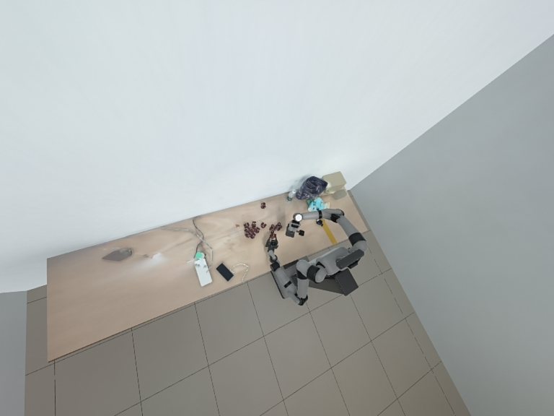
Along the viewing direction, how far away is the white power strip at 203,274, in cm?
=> 134
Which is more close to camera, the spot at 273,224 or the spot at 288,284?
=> spot at 288,284
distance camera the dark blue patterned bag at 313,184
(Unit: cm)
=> 169
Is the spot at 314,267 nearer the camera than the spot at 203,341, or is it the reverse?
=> spot at 314,267
